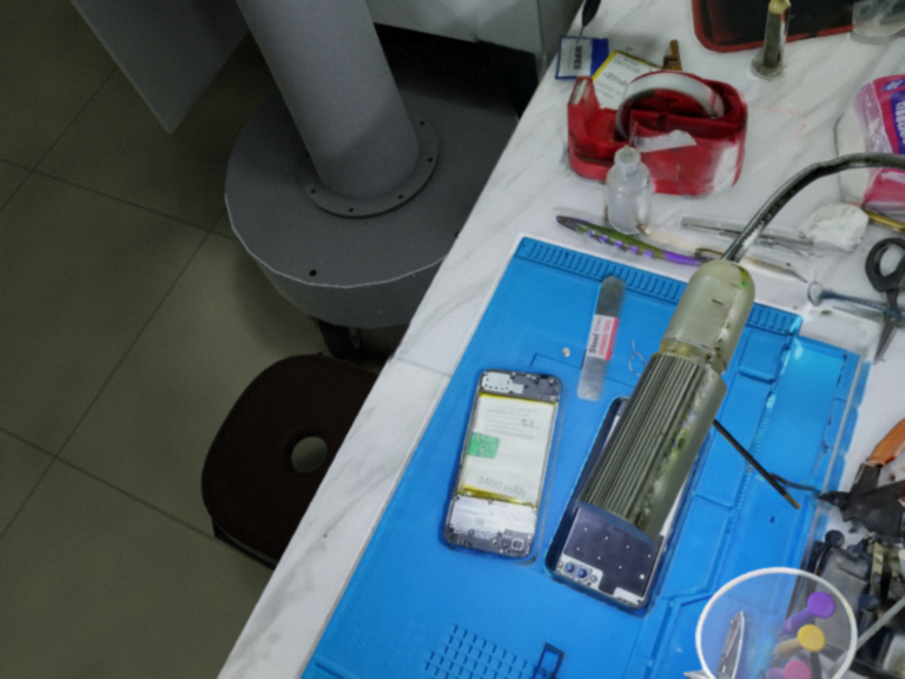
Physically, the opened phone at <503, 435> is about 153 millimeters in length.
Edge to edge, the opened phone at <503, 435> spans 71 millimeters.
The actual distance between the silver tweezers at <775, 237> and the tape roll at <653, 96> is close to 165 millimeters.
